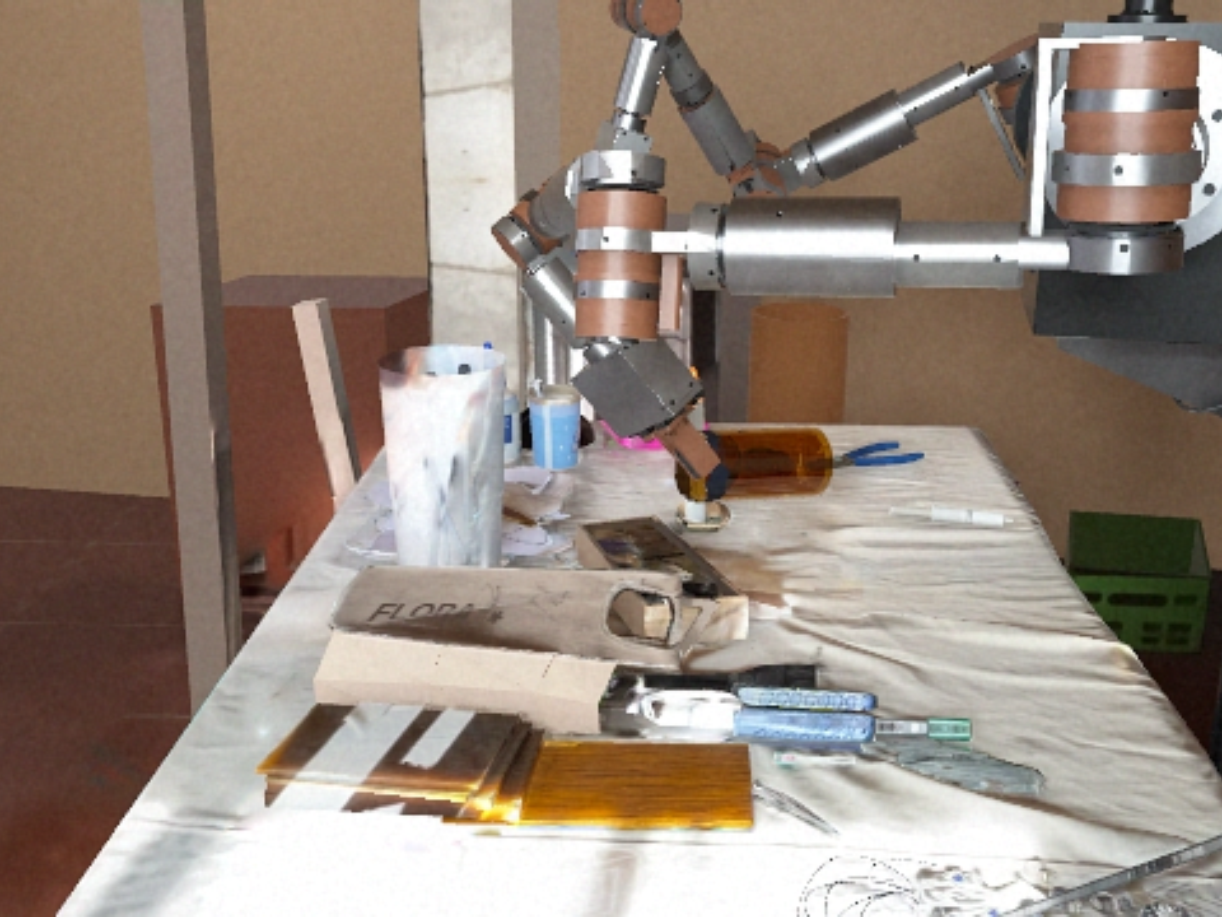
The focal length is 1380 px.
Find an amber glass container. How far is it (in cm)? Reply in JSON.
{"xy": [772, 459], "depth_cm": 141.4}
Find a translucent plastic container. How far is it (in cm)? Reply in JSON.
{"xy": [451, 500], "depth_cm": 122.8}
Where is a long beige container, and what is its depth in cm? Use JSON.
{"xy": [540, 617], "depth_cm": 112.9}
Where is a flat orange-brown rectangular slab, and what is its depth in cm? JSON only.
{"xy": [604, 773], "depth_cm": 103.1}
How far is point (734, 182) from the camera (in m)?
1.79
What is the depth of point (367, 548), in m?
1.42
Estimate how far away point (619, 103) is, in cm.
165.0
